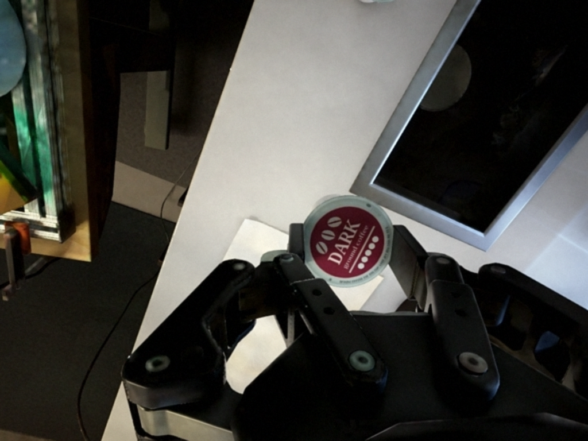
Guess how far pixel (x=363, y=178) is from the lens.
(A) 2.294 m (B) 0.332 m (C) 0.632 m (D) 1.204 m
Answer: B
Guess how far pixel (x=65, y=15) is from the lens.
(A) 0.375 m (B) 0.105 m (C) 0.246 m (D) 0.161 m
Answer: A
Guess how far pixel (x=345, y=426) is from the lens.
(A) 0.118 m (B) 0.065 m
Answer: B
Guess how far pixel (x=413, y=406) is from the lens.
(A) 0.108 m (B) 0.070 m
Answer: B
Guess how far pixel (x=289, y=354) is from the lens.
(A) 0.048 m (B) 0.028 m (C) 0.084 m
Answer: C
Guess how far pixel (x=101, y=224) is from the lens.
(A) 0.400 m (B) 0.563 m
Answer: B
